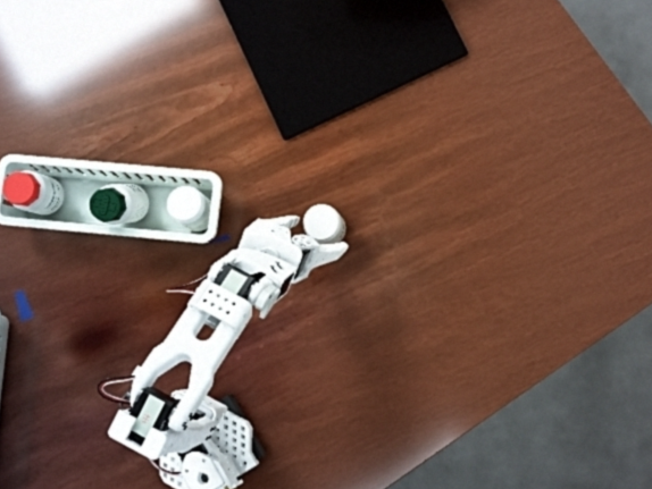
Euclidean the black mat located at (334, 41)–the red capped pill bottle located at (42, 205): 38.4cm.
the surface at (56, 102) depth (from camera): 118.9cm.
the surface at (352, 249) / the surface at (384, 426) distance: 20.5cm.
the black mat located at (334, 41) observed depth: 114.6cm.
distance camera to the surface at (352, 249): 112.1cm.
